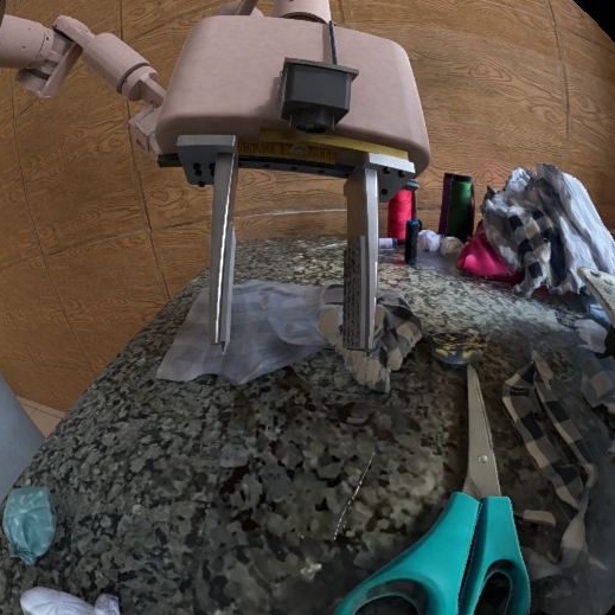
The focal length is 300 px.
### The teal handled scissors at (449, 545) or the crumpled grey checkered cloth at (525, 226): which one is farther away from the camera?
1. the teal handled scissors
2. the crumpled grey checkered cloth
2

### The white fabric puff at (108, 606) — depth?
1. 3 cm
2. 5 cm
2

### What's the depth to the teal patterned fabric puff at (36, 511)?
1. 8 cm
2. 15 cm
1

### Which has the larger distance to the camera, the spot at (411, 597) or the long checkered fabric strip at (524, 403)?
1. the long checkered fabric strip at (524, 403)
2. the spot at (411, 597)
1

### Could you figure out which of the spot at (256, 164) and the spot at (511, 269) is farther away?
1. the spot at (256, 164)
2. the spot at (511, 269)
2

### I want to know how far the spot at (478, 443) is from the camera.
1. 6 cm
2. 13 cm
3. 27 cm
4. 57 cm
2

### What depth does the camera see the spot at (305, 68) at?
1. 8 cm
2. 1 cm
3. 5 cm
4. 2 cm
1

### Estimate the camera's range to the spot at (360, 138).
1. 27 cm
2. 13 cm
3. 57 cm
2

